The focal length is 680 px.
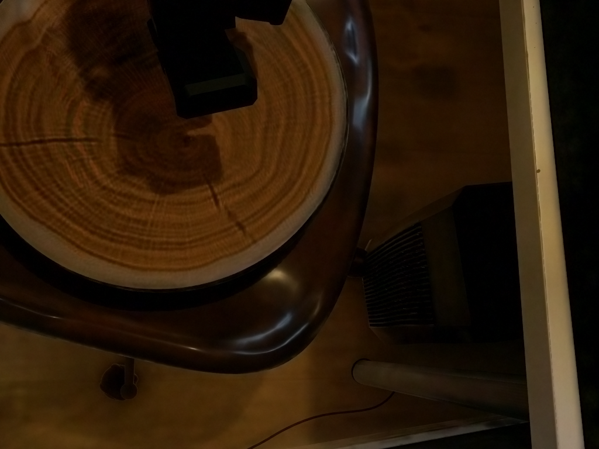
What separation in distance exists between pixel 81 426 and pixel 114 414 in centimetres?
5.4

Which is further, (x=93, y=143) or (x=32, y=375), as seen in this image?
(x=32, y=375)

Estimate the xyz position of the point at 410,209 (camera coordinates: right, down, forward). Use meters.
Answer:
(0.206, -0.028, 1.253)

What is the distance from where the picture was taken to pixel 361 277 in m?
1.216

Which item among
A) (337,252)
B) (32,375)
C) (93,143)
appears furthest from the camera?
(32,375)

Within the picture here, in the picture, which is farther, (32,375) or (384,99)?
(384,99)

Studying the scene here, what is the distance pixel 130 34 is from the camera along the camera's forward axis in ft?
2.111

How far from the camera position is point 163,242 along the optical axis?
2.012ft

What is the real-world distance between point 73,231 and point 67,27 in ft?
0.636

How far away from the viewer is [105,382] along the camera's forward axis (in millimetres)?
1067

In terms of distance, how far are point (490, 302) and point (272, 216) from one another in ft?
1.056

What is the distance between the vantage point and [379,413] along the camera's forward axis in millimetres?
1182

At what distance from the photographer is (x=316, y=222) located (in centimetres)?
73.4

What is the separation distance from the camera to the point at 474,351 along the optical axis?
4.035 ft

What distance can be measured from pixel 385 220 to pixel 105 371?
54.9 cm

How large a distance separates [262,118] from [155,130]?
0.332 ft

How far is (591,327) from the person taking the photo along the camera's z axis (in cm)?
47.4

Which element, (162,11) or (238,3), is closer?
(238,3)

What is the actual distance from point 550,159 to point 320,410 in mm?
779

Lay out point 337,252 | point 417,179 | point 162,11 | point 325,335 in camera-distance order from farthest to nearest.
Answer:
point 417,179 → point 325,335 → point 337,252 → point 162,11

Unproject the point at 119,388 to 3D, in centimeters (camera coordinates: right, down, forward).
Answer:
(-28.2, 25.7, 106.4)

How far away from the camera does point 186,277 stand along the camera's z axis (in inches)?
24.21

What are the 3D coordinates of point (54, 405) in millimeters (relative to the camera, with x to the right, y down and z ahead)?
(-395, 291, 1094)
